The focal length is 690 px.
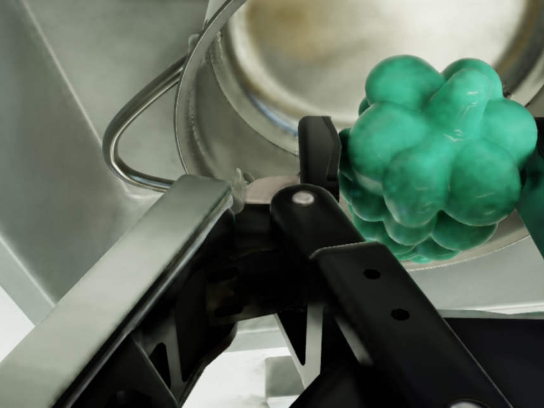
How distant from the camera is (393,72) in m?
0.146

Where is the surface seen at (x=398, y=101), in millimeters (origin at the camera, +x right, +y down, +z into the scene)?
(27, -21, 145)

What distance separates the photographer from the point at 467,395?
0.078 m

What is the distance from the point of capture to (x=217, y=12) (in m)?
0.166

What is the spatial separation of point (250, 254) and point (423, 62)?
6.1 cm

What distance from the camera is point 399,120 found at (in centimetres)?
14.1

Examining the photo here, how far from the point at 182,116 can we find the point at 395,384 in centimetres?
12.6

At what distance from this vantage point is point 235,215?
0.128 metres

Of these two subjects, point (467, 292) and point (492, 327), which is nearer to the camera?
point (492, 327)

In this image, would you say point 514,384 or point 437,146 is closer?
point 514,384

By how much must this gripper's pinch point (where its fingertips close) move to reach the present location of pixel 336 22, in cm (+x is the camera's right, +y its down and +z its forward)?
(-1.4, -4.8, 6.9)

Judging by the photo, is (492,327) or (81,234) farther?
(81,234)

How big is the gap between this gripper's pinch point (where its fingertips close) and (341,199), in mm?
91

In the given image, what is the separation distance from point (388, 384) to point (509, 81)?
0.650 feet

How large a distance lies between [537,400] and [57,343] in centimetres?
6.0

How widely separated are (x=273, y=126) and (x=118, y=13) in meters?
0.071

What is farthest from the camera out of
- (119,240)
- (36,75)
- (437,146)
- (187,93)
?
(36,75)

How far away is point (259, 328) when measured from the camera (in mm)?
261

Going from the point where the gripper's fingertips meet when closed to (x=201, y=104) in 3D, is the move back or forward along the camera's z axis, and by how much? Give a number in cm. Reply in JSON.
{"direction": "forward", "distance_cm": 4.7}

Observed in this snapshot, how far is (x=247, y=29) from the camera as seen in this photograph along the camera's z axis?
0.789ft

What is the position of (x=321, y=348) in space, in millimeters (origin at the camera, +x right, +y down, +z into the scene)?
(8, 22, 105)

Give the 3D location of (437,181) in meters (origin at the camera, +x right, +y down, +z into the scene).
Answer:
(0.033, -0.005, 0.138)

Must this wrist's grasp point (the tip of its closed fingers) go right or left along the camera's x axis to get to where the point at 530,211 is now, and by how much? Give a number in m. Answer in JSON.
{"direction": "right", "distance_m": 0.022}

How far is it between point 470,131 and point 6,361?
0.320ft

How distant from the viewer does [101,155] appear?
287 millimetres

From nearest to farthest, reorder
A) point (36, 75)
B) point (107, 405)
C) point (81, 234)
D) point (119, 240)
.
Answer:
point (107, 405) → point (119, 240) → point (36, 75) → point (81, 234)

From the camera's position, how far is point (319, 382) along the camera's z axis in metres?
0.090
